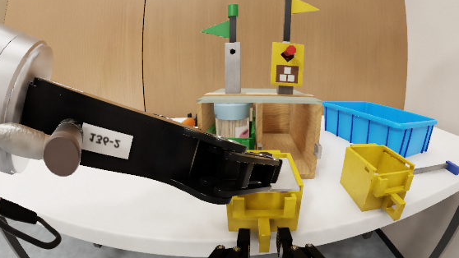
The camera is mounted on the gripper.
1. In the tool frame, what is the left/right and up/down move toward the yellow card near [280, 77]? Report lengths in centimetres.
It's 2.4 centimetres to the right and 13.2 centimetres up.
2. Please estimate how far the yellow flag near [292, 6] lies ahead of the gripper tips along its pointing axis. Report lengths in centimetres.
12.3 centimetres or so.
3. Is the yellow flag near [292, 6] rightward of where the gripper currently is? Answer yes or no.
Yes
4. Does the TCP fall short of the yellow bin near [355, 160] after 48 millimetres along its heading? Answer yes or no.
Yes
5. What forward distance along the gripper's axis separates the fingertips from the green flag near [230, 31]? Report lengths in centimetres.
The green flag near [230, 31] is 12.6 centimetres ahead.
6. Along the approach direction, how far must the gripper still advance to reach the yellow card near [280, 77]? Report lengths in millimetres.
Roughly 116 millimetres ahead of the tips.
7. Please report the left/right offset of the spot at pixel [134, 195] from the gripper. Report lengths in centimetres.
14.9 centimetres to the left or so.
